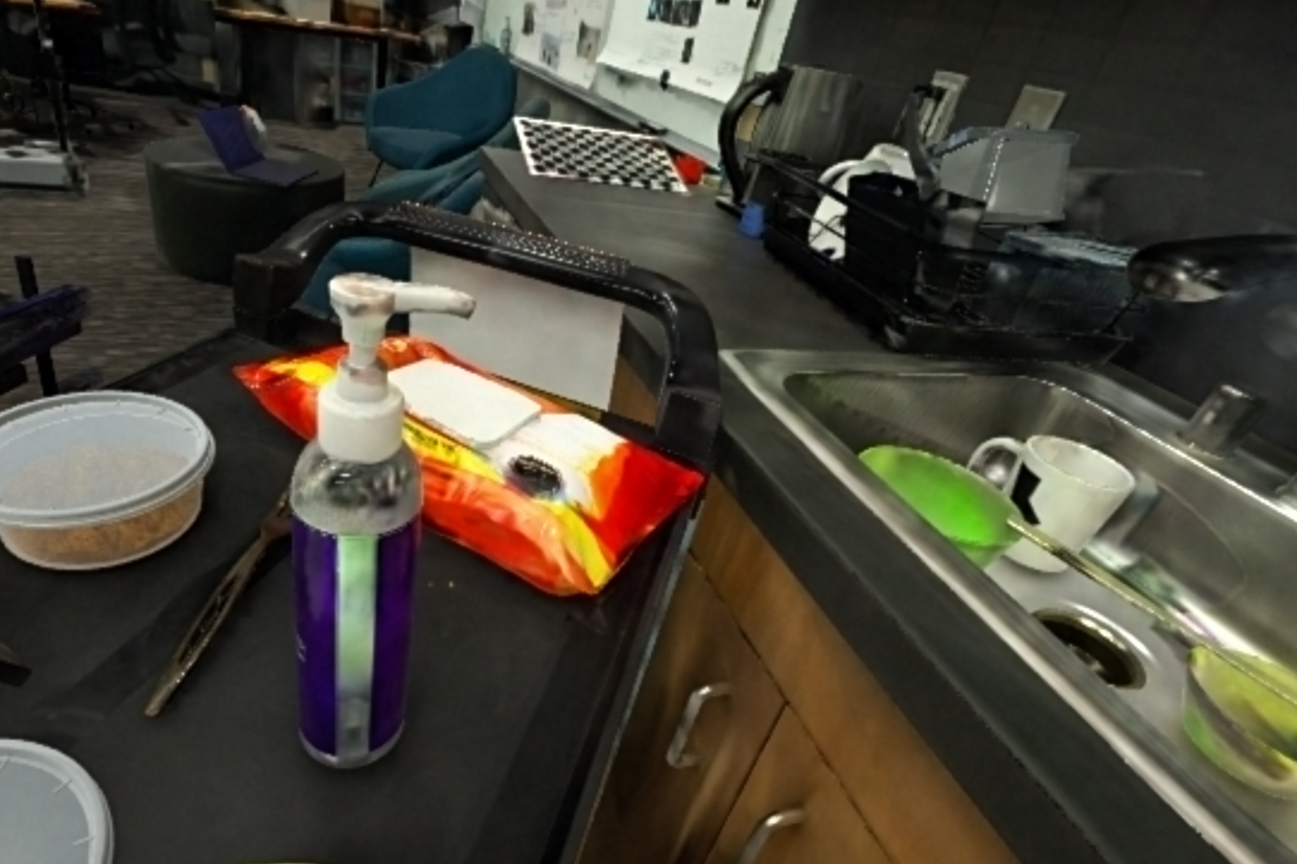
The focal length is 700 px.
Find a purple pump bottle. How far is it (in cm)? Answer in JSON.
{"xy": [360, 544], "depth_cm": 23.3}
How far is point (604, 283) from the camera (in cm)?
58.1
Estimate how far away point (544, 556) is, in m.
0.394
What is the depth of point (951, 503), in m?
0.649
